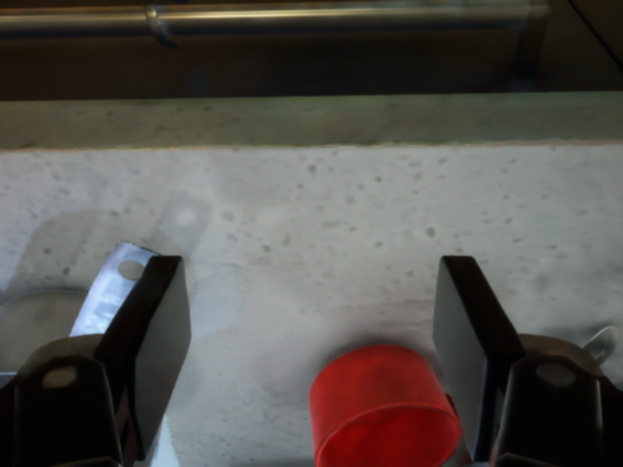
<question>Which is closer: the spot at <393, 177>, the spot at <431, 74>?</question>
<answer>The nearer one is the spot at <393, 177>.</answer>
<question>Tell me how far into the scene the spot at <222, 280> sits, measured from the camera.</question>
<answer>240 mm from the camera.</answer>
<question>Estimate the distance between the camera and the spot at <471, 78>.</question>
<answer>The camera is 260 mm from the spot at <471, 78>.</answer>
